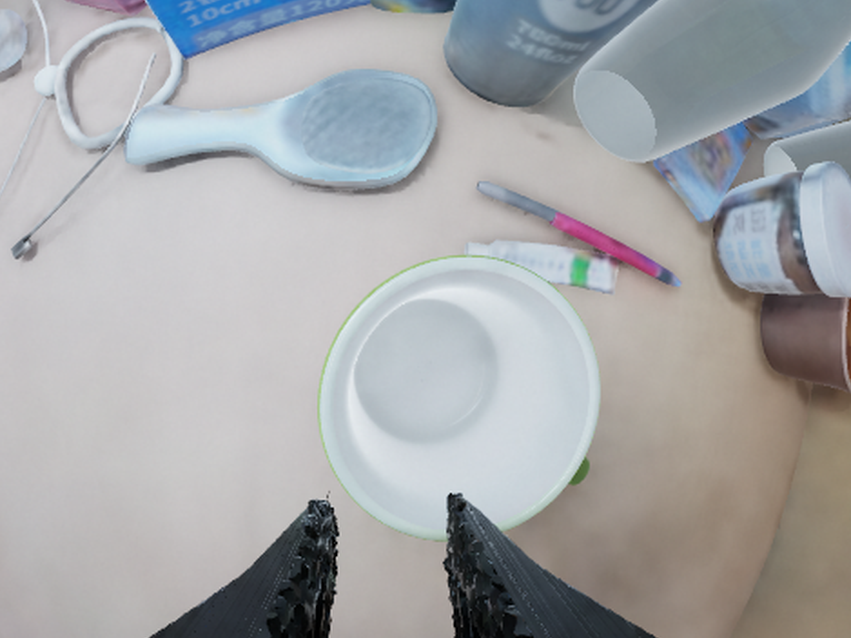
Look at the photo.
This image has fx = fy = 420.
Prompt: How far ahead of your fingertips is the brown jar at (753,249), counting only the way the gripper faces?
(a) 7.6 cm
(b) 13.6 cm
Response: (b)

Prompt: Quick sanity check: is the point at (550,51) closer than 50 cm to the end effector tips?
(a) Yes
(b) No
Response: (a)

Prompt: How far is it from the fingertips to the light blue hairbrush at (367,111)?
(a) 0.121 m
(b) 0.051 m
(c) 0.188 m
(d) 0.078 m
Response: (c)

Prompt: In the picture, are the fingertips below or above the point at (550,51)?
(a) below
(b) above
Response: (a)

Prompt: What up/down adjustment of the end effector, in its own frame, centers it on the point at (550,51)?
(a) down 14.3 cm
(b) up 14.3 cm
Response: (b)

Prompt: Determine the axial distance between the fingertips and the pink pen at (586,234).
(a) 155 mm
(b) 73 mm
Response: (a)

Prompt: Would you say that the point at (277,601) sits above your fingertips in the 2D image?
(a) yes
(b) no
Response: (b)

